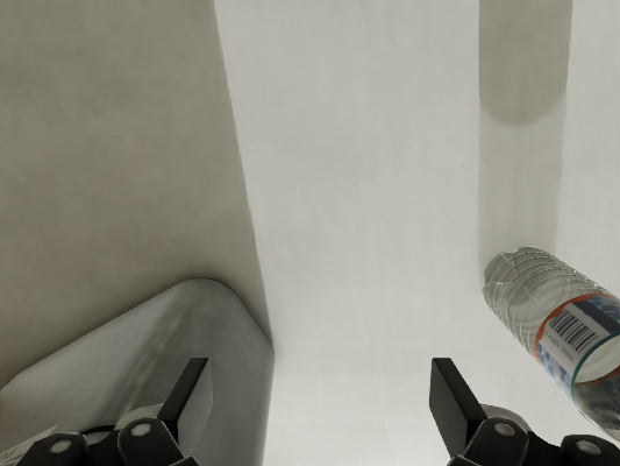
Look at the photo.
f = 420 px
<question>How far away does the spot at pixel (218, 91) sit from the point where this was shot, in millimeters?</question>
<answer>Around 309 millimeters</answer>
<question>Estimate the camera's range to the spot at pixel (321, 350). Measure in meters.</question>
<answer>Around 0.379 meters</answer>
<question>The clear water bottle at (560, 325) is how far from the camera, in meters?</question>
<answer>Around 0.250 meters</answer>
